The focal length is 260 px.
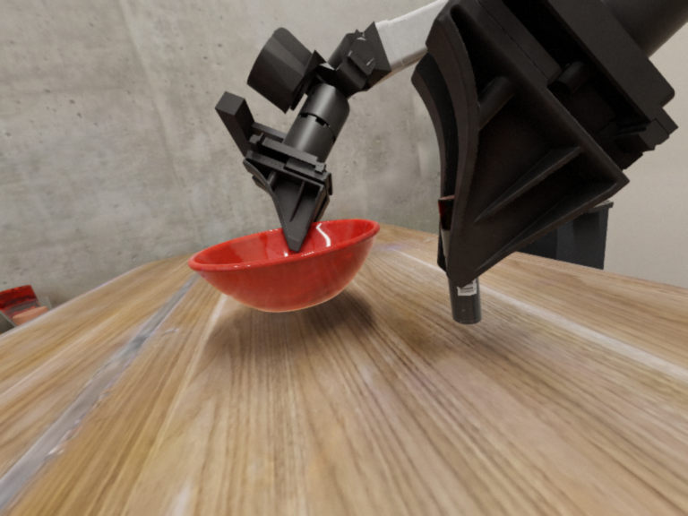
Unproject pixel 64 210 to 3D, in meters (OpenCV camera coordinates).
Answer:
(-0.831, -0.142, 0.774)

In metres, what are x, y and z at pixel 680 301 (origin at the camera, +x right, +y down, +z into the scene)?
(0.245, 0.032, 0.190)

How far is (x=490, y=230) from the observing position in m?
0.13

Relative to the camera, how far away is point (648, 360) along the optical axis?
147 mm

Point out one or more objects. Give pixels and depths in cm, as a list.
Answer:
- red bowl [279, 274]: 16.3 cm

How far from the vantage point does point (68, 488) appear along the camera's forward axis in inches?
5.33

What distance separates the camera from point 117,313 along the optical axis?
396 millimetres

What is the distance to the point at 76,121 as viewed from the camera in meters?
0.74

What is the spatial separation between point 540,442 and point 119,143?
108.7 centimetres

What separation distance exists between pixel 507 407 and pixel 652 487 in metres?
0.05

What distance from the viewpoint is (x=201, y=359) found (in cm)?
23.1

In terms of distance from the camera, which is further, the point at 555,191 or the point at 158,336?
the point at 158,336

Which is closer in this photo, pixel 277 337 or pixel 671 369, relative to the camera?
pixel 671 369

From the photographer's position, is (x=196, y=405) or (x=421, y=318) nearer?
(x=196, y=405)

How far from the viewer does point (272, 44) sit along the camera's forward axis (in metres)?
0.28

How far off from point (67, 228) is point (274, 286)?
1004mm

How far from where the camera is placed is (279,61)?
28.6 centimetres

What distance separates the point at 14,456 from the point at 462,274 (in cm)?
29.4
